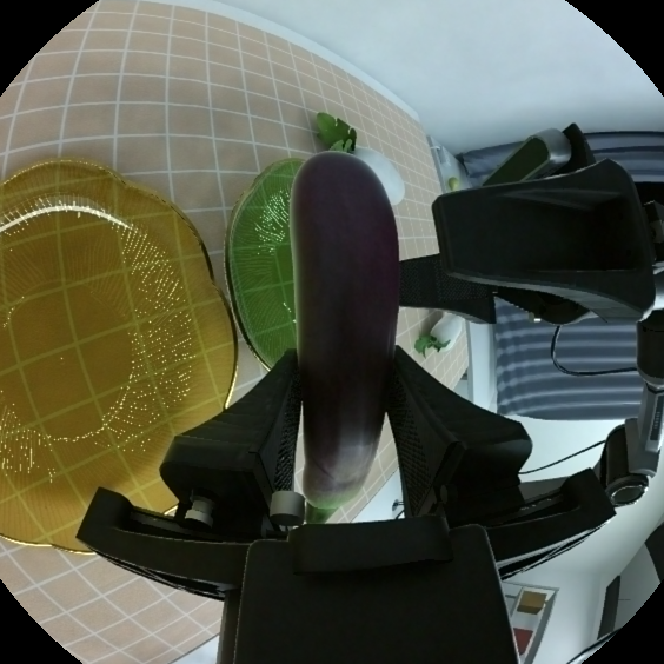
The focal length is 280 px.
**Question:** Please determine how far apart the spot at 386,233 and the purple eggplant @ 331,240 are. Answer in centimeters. A rough figure will do. Number only.
**Answer:** 2

**Question:** Please determine how far apart the white radish @ 438,334 and the spot at 549,359 are. Answer in centimeters. A rough figure will do. Number only.
**Answer:** 90

**Question:** Please determine how far apart the spot at 359,392 and the spot at 318,93 are. Answer in centimeters. A rough figure will do. Number only.
**Answer:** 44

**Question:** Please determine how far apart the spot at 310,279 and the spot at 159,186 are. Answer in centimeters. A rough figure will do. Number only.
**Answer:** 19

**Question:** depth from camera for the white radish @ 438,334
Answer in centimeters. A rough figure will do. Number only.
**Answer:** 51

**Question:** I'd like the distance from the camera to the purple eggplant @ 331,240. Answer in centimeters. A rough figure will do. Number only.
**Answer:** 9

